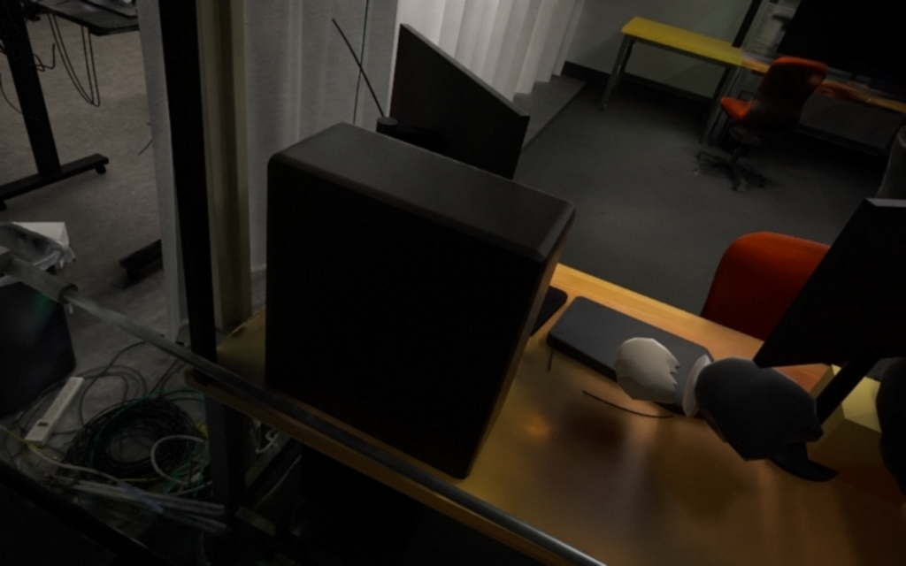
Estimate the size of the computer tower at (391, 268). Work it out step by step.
Actual span ~ 53.3 cm
Opposite edges: (334, 418), (435, 153)
Apparent span = sqrt((435 - 334)**2 + (418 - 153)**2) = 284 px
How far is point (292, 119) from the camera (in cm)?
235.3
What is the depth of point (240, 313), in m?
1.261
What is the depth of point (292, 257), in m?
0.925
